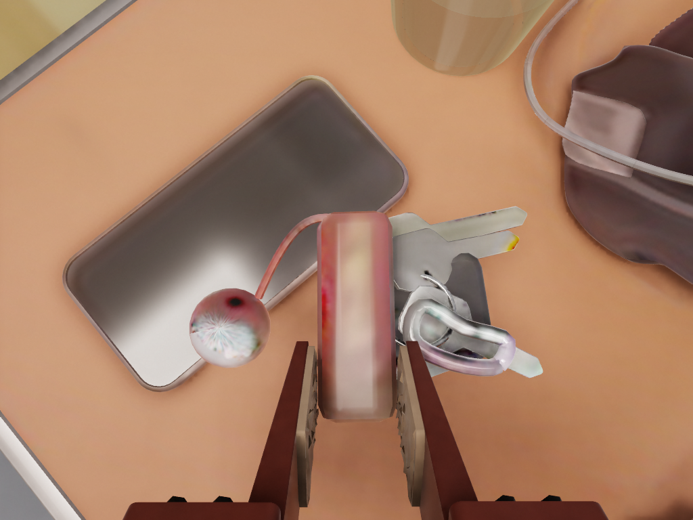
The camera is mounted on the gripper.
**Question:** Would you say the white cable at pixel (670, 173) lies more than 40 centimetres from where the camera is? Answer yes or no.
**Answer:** no

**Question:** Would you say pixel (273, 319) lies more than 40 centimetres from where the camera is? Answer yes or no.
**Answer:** no

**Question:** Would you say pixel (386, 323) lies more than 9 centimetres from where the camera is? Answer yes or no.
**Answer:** yes

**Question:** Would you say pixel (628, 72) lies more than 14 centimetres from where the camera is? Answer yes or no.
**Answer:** yes

